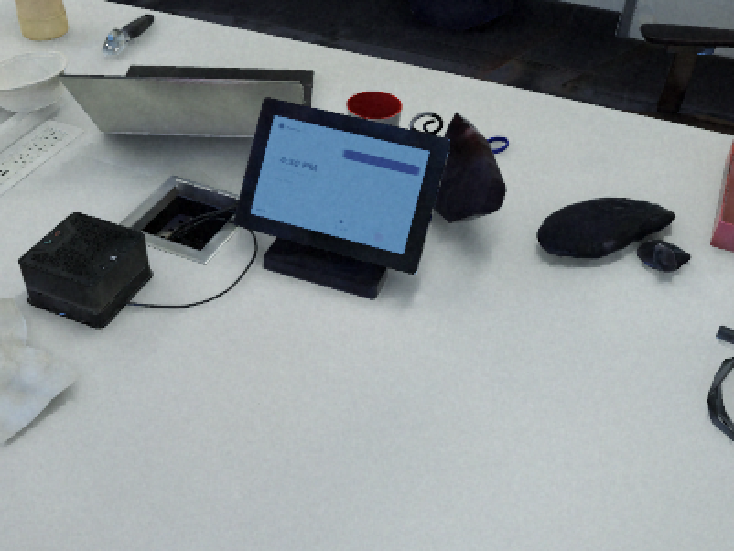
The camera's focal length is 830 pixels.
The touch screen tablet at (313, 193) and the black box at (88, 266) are 30.1 cm apart.
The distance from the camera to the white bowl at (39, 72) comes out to 144.3 cm.
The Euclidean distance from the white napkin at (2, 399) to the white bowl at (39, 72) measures 73.2 cm.
